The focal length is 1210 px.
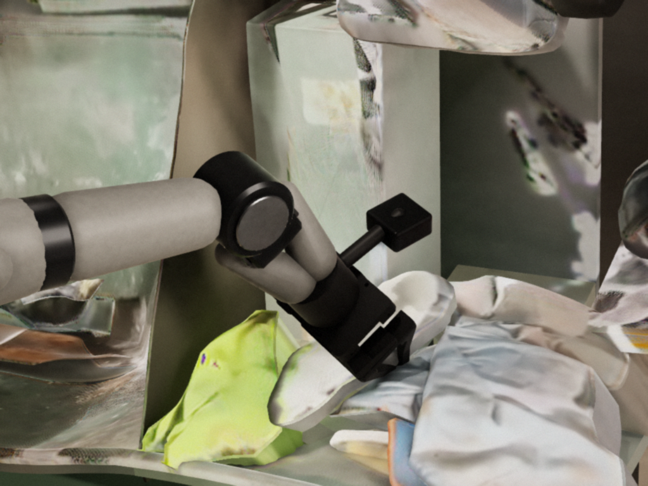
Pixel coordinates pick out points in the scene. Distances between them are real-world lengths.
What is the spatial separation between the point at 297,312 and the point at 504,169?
33.2 centimetres

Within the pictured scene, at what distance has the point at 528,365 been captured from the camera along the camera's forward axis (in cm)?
102.6

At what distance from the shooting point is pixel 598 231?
122.4 centimetres

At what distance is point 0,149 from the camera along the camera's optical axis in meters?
1.450

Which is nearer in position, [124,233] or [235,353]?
[124,233]

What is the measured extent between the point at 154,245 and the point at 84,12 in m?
0.567

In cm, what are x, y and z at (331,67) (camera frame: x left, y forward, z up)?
(-0.7, 108.3, 15.7)

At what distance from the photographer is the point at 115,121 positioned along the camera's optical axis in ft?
4.469

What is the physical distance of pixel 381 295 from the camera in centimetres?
100.3

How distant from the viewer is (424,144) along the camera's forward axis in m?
1.179

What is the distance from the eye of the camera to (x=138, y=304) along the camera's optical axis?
1394mm

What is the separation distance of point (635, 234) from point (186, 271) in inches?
16.91

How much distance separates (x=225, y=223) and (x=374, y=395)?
0.804ft

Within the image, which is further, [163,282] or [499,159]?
[499,159]

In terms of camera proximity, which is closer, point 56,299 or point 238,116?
point 238,116

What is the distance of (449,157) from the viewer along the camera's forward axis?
124.9cm

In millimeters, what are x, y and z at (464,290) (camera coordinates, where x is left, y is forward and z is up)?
(-133, 1141, -44)
